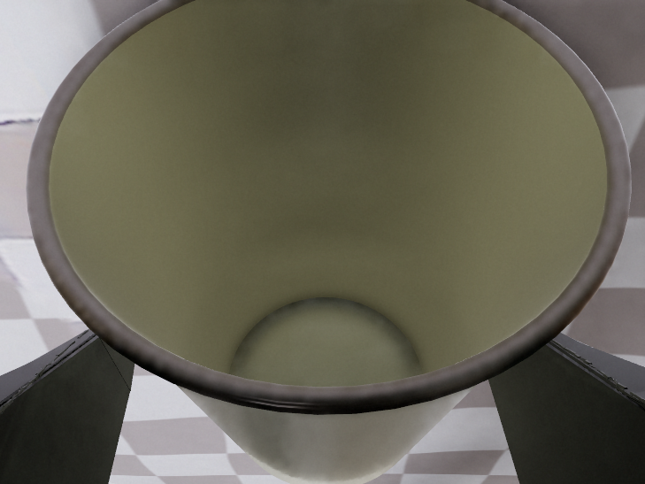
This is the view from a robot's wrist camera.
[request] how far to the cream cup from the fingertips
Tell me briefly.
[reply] The cream cup is 2.4 cm away.
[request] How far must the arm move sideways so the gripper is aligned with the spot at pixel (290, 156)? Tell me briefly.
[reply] 0.3 cm to the left.
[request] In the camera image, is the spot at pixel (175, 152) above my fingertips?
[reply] Yes.
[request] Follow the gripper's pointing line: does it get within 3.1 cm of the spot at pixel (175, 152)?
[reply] no
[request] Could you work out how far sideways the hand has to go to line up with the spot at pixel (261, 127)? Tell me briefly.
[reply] Looks like 0.9 cm to the left.
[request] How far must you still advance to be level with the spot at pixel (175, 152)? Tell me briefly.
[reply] About 0.9 cm.
